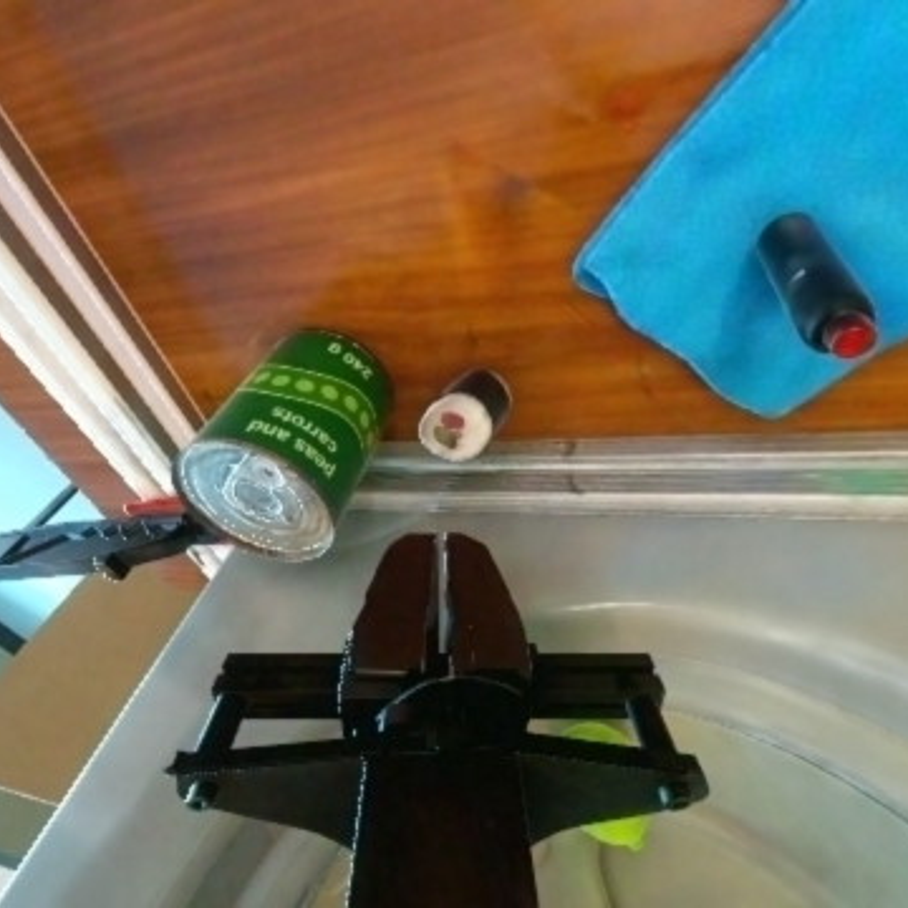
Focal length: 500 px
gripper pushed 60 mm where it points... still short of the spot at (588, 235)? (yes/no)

Yes.

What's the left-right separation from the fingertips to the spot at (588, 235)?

52 mm right.

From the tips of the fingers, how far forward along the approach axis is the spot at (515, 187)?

74 mm.

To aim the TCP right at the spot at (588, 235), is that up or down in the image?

Up.

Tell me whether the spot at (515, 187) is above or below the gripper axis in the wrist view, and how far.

102 mm up.

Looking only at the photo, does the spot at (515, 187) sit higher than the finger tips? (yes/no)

Yes.

